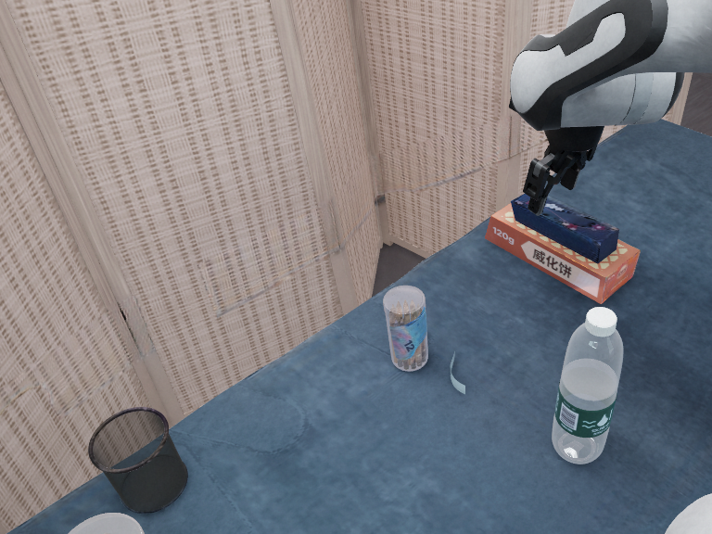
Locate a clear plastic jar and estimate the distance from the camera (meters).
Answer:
(412, 346), 0.939 meters

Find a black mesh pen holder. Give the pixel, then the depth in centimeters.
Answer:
[151,469], 81.2 centimeters

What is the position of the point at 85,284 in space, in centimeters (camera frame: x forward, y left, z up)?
(146.0, 55.0, -3.5)

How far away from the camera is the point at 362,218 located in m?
2.028

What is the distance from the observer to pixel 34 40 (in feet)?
3.952

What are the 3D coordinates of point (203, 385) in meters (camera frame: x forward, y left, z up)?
(1.824, 0.391, -0.305)

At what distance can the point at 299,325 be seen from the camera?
1.853m

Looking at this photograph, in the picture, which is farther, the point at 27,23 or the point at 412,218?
the point at 412,218

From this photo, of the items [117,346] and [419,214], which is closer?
[117,346]

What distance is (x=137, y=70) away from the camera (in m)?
1.300

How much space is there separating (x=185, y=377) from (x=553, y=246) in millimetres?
1072

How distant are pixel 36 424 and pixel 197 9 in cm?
82.9

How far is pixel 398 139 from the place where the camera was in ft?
6.676

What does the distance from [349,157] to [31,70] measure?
2.717ft

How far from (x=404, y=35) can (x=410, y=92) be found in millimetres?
159

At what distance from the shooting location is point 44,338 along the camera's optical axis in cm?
135.5

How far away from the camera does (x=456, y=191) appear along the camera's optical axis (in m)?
1.991

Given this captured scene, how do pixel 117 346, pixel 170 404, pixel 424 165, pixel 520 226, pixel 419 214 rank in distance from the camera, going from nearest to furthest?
pixel 520 226 → pixel 117 346 → pixel 170 404 → pixel 424 165 → pixel 419 214

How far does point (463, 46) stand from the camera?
66.79 inches

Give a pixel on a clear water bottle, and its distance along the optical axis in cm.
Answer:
(594, 389), 73.4 cm

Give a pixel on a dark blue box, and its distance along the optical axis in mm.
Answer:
(589, 237), 1014 mm
